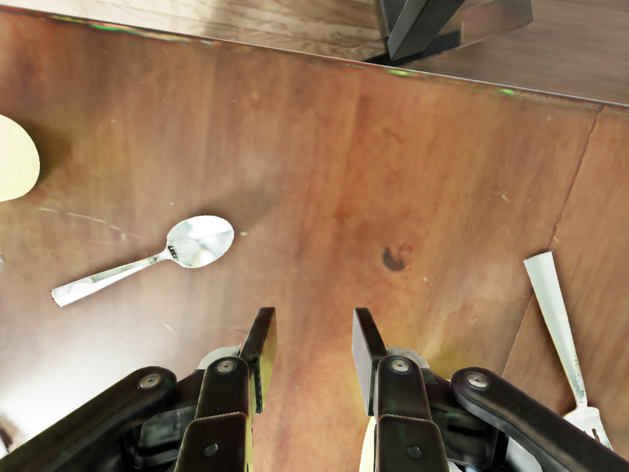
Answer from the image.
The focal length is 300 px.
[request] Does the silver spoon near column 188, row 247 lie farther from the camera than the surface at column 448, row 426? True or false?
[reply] True
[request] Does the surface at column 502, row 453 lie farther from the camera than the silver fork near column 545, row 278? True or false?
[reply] False
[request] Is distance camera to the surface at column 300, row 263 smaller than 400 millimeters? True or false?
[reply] True
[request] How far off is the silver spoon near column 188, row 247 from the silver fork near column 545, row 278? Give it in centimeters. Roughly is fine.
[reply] ~25 centimeters
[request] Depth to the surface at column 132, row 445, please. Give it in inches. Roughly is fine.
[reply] It's 3 inches away.
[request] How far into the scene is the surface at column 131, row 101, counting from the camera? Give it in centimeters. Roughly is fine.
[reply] Looks like 19 centimeters.
